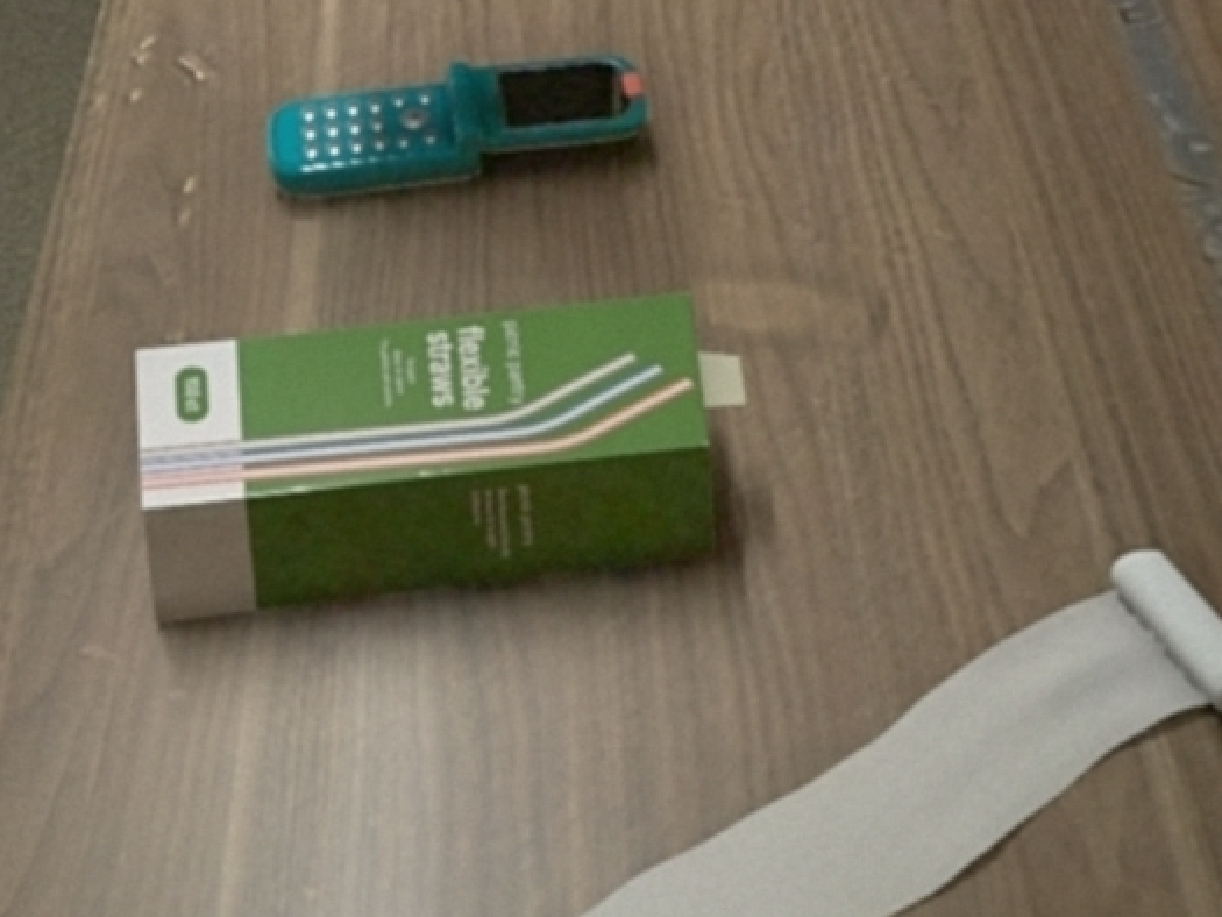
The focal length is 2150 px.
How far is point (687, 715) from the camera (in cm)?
67.7
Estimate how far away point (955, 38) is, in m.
0.920
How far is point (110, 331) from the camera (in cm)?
84.0
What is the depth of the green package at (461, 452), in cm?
69.3
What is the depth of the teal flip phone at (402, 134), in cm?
88.3
